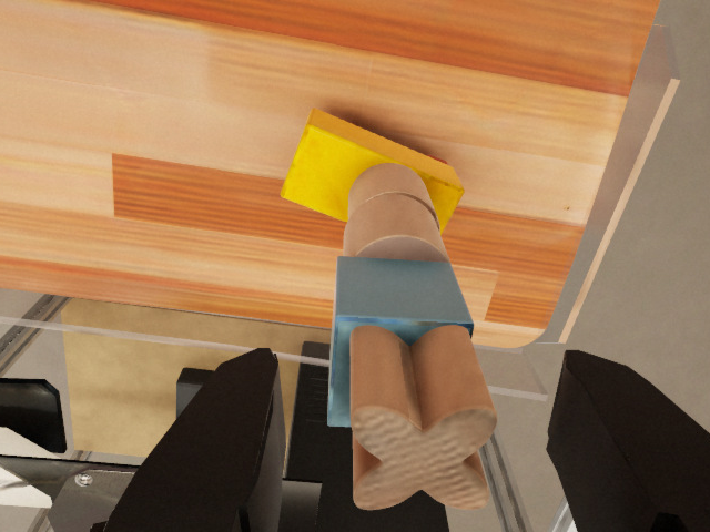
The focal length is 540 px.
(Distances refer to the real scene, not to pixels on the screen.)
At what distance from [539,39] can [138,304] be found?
0.23 m

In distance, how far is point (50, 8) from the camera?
21.5cm

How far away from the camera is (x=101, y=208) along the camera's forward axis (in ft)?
0.83

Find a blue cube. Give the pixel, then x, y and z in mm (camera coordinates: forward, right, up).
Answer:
(419, 299), at (118, 14, -7)

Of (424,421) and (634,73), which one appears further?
(634,73)

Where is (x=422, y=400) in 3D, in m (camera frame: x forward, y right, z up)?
(0.097, 0.012, -0.024)

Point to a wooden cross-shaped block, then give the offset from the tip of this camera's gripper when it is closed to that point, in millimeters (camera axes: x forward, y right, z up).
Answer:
[425, 431], offset (-16, -1, -3)

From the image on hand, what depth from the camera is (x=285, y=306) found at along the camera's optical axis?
0.920ft

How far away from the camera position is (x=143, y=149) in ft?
0.79

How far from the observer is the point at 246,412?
8.5 cm

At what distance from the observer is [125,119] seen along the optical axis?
236 millimetres

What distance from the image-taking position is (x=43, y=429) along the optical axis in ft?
1.12

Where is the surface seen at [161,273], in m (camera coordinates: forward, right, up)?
(0.271, -0.097, -0.004)

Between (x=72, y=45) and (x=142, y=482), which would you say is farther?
(x=72, y=45)

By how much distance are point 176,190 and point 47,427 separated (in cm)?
19.8

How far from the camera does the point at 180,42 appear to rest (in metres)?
0.22

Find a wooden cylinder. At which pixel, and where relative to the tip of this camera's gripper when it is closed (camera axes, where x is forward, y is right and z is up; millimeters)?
(406, 236), offset (26, 0, 33)

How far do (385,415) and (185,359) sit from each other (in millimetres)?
708

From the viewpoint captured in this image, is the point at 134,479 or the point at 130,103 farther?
the point at 130,103

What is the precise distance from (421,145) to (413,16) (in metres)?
0.05

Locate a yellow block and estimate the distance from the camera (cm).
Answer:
(324, 172), 18.8 cm
